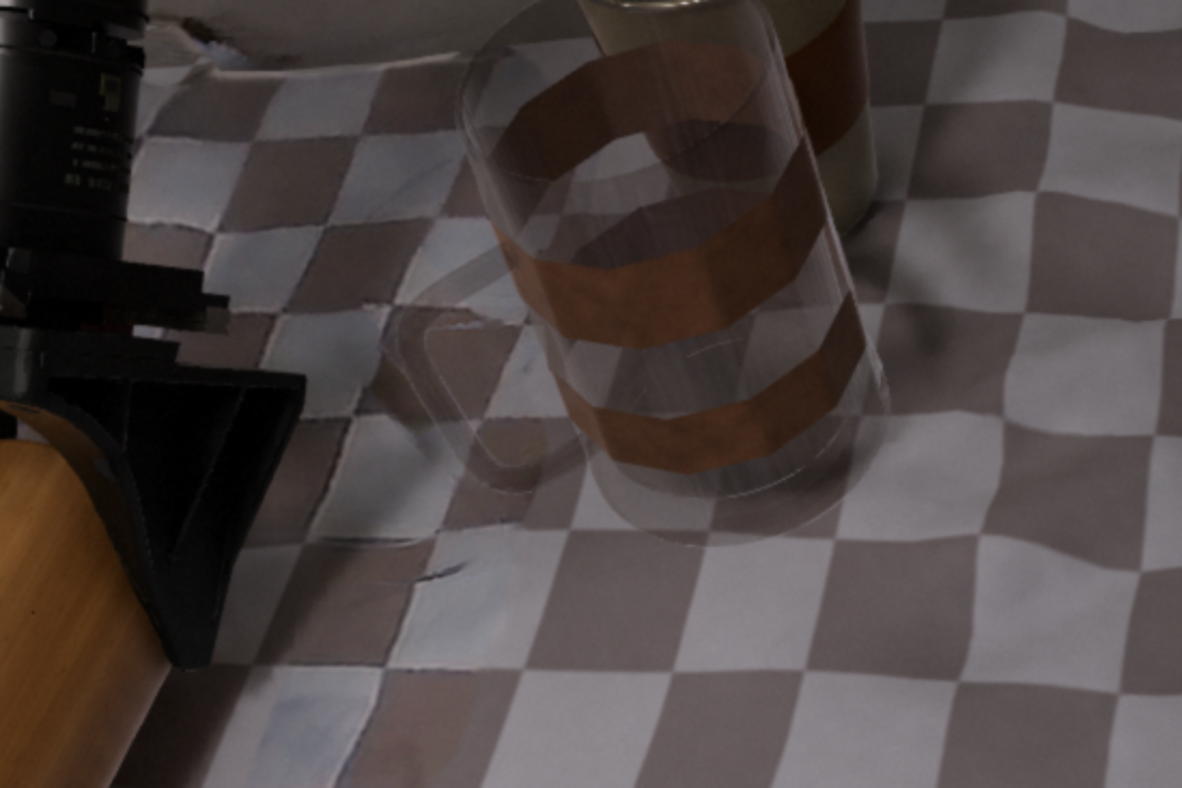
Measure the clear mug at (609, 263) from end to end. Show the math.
Real size: about 14.5 cm
Edge pixels: (527, 4), (699, 546)
Size in the image = sqrt((699 - 527)^2 + (546 - 4)^2) = 569 px
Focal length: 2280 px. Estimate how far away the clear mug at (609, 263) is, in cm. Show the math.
Depth = focal length * real size / size in the image = 2280 * 14.5 / 569 = 58.1 cm
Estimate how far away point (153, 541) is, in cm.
55.8
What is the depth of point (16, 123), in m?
0.53
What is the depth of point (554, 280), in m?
0.53
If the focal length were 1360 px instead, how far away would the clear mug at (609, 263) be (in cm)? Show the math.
Depth = focal length * real size / size in the image = 1360 * 14.5 / 569 = 34.7 cm
